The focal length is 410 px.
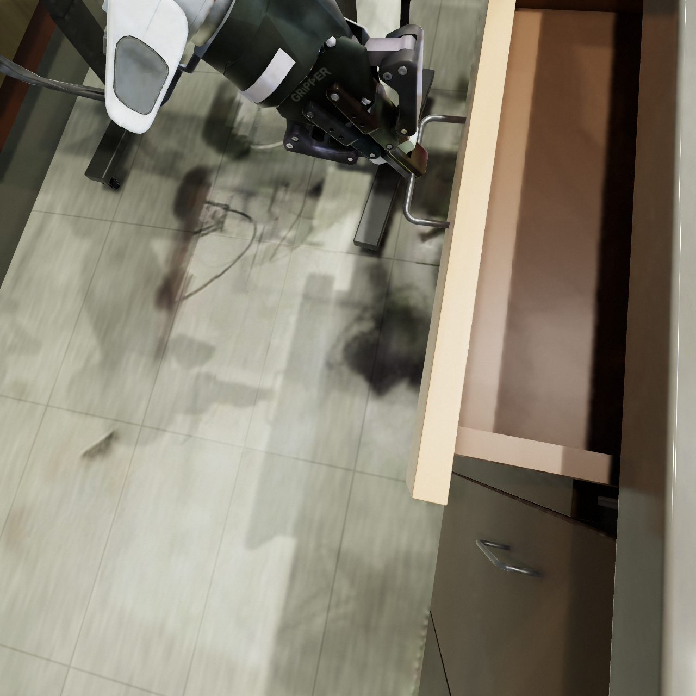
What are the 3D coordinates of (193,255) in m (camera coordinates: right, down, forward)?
(-0.475, -0.285, 1.263)

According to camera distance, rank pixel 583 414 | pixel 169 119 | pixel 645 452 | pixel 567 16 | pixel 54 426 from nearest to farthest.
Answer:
pixel 645 452 < pixel 583 414 < pixel 567 16 < pixel 54 426 < pixel 169 119

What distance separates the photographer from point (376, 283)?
3.871ft

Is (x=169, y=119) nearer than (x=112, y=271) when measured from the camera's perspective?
No

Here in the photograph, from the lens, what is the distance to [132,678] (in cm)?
100.2

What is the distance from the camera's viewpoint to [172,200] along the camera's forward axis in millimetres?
1318

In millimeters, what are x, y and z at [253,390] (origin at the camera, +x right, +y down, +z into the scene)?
(-263, 117, 1142)

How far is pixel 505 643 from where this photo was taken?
40.1 cm

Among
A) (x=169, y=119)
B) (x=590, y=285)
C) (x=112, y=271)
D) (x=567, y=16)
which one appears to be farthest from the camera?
(x=169, y=119)

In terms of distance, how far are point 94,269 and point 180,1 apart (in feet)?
4.315

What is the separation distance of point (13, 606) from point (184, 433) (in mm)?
610

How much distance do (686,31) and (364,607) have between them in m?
1.113

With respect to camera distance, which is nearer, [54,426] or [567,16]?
[567,16]

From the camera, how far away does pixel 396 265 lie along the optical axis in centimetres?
118.7

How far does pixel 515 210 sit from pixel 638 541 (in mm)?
259

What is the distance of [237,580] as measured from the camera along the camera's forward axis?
1.030 m

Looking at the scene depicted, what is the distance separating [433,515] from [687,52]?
38.83 inches

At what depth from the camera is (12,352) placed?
124.8 centimetres

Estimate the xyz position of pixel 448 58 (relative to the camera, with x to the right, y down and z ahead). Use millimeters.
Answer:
(329, -943, 1338)

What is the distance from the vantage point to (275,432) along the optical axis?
3.636 ft

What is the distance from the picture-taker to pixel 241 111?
4.506 ft

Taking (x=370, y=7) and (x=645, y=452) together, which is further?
(x=370, y=7)

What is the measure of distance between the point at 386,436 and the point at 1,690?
3.787ft
